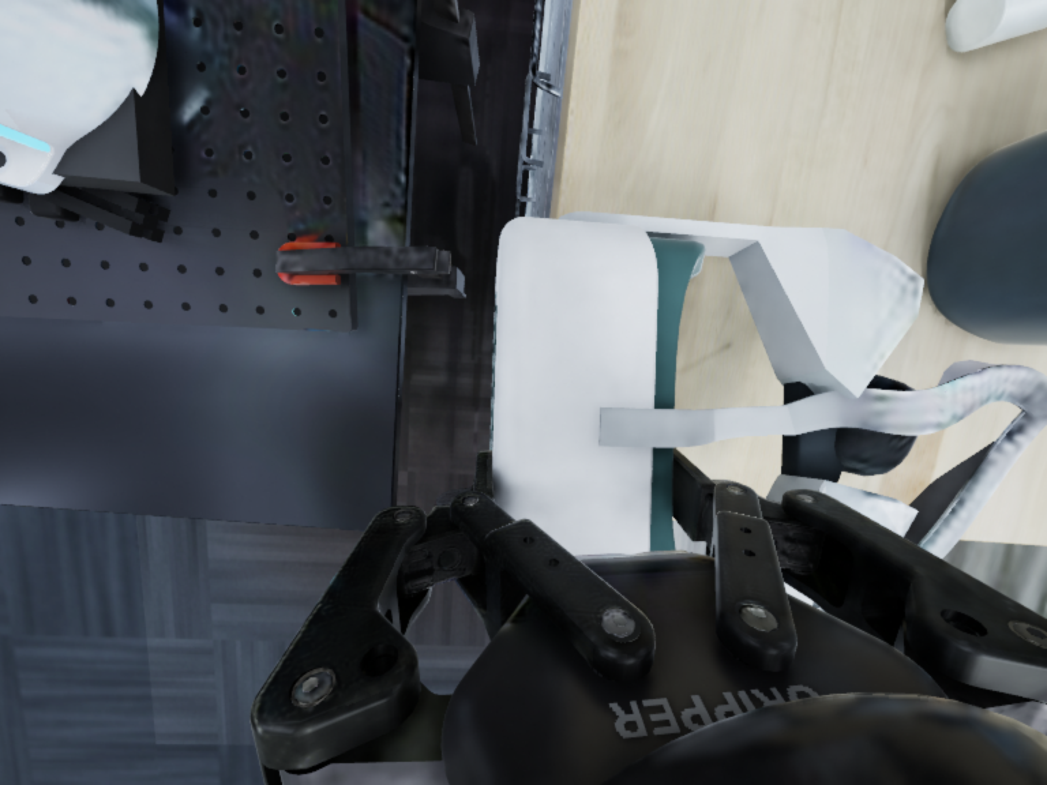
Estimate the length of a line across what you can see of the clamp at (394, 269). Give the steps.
True size: about 13.2 cm
Opposite edges: (276, 262), (461, 273)
Apparent size = sqrt((461 - 276)^2 + (273 - 262)^2) = 185 px
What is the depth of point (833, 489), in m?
0.169
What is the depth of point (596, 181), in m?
0.259
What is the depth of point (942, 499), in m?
0.173
